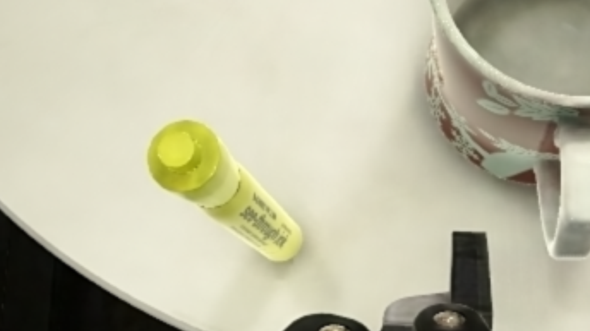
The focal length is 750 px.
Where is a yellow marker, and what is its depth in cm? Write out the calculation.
Pixel: (263, 228)
Opposite edges: (238, 237), (273, 199)
Span in the image = √((273 - 238)² + (237 - 199)²) = 52 px
Actual span ≈ 1.7 cm
Depth = focal length × actual span / span in the image = 750 × 1.7 / 52 = 24.5 cm
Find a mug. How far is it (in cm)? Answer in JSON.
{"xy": [578, 6], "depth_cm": 30.3}
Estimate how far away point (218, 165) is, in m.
0.18
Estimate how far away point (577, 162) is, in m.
0.20
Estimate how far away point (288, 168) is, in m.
0.30
